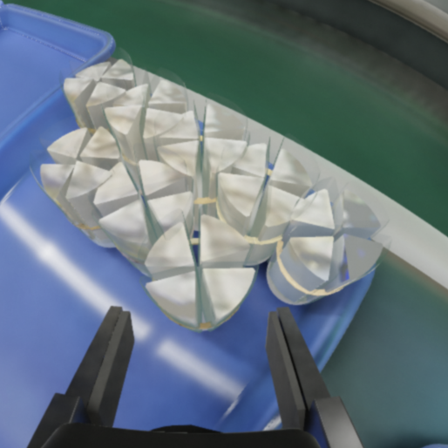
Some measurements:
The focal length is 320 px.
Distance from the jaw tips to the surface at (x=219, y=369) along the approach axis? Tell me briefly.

Still 0.039 meters.

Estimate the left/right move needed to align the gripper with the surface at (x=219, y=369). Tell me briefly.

Maybe 0.010 meters to the right.

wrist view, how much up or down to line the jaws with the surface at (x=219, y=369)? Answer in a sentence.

The surface at (x=219, y=369) is 0.064 meters down.

